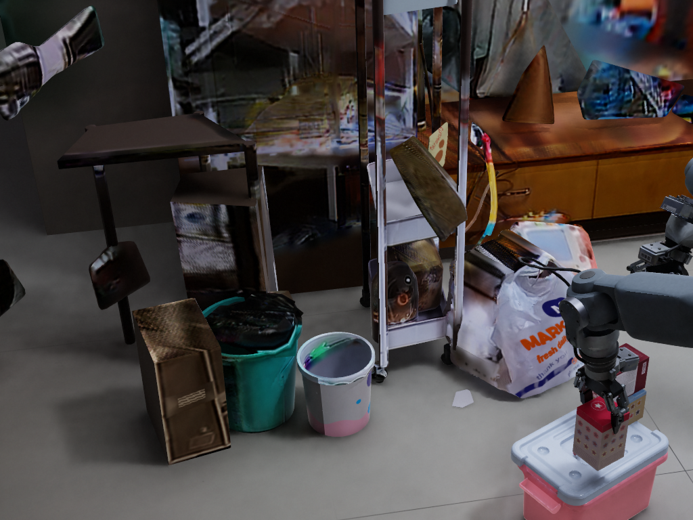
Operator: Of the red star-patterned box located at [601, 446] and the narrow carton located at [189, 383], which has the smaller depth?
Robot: red star-patterned box
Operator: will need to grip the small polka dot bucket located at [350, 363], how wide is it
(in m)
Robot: 0.15
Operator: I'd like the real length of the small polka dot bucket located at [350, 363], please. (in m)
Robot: 0.24
